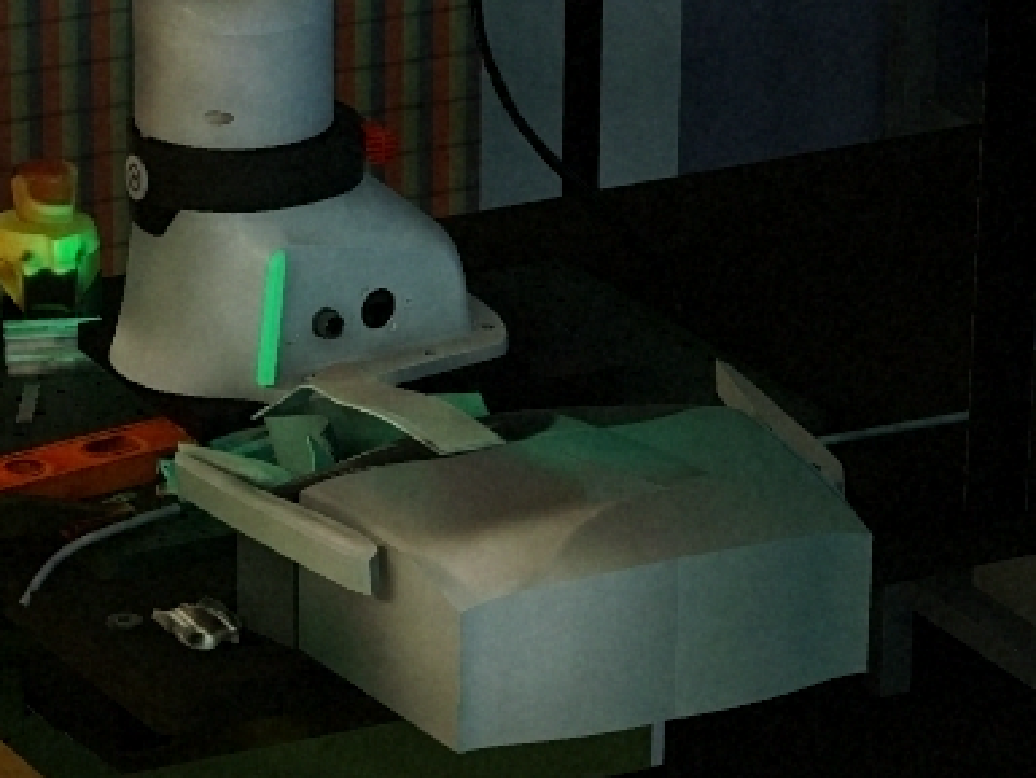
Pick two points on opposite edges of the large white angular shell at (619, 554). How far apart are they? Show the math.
True span ≈ 32.8 cm
Edge pixels: (237, 558), (871, 553)
Apparent span = sqrt((871 - 237)^2 + (558 - 553)^2) = 634 px
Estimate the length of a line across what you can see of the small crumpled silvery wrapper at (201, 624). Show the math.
True span ≈ 3.6 cm
Edge pixels: (172, 634), (236, 614)
Apparent span = sqrt((236 - 172)^2 + (634 - 614)^2) = 67 px
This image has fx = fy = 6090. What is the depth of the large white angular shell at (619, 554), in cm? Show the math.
Distance = focal length * true span / apparent span = 6090 * 32.8 / 634 = 315.1 cm
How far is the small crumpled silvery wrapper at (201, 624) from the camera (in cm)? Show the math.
Distance = focal length * true span / apparent span = 6090 * 3.6 / 67 = 327.2 cm
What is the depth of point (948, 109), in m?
4.911
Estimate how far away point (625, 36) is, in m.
4.758
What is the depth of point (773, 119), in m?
4.946
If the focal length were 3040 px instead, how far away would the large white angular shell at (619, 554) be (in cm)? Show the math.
Distance = focal length * true span / apparent span = 3040 * 32.8 / 634 = 157.3 cm
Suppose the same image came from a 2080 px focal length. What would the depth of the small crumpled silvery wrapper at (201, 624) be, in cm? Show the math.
Distance = focal length * true span / apparent span = 2080 * 3.6 / 67 = 111.8 cm
